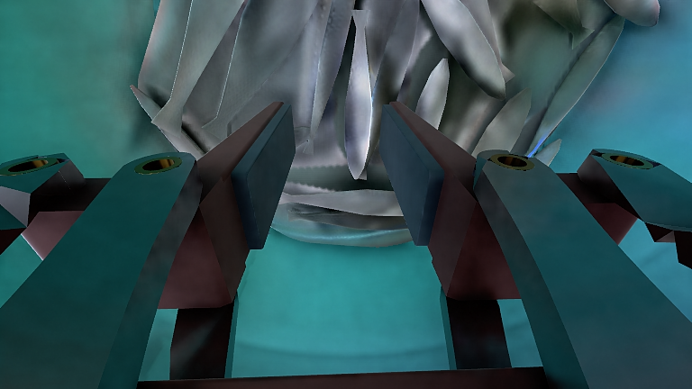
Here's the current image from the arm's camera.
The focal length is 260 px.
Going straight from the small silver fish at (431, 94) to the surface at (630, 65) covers 8.9 centimeters.
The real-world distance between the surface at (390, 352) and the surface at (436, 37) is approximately 15.4 centimeters.
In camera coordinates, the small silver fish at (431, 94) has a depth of 11.1 centimeters.
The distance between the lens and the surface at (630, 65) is 11.3 centimeters.
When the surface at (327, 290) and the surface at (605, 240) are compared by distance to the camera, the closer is the surface at (605, 240).
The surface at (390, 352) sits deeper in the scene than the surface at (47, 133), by 4.0 centimeters.
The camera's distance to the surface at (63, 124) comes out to 10.2 centimeters.
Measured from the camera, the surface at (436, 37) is 11.1 centimeters away.
